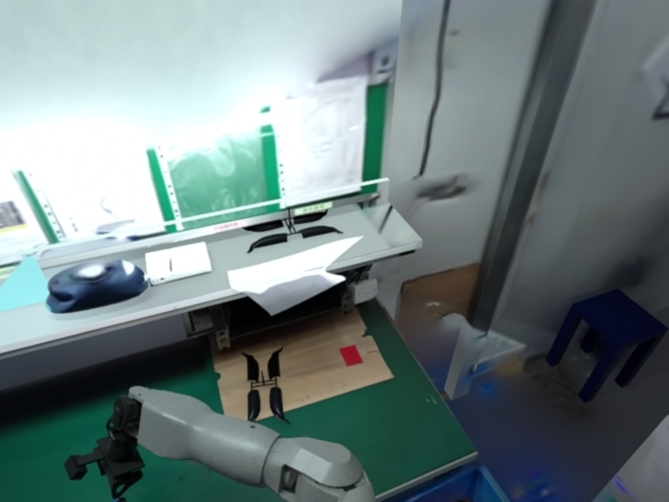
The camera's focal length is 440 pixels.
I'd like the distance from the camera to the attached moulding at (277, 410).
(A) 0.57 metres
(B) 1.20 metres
(B) 1.20 metres
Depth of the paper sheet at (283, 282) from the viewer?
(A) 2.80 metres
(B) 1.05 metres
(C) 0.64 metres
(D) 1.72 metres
(B) 1.05 metres
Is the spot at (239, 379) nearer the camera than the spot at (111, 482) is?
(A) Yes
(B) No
(B) No
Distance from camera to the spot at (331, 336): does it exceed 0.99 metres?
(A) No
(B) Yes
(B) Yes
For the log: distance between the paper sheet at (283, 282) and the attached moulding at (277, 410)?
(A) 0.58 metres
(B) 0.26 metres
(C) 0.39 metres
(C) 0.39 metres
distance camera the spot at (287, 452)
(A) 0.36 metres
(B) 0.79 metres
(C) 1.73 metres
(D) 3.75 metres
(B) 0.79 metres
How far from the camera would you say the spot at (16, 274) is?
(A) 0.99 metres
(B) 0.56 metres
(A) 0.99 metres
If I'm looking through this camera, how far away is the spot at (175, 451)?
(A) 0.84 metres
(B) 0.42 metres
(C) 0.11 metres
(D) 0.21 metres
(A) 0.84 metres
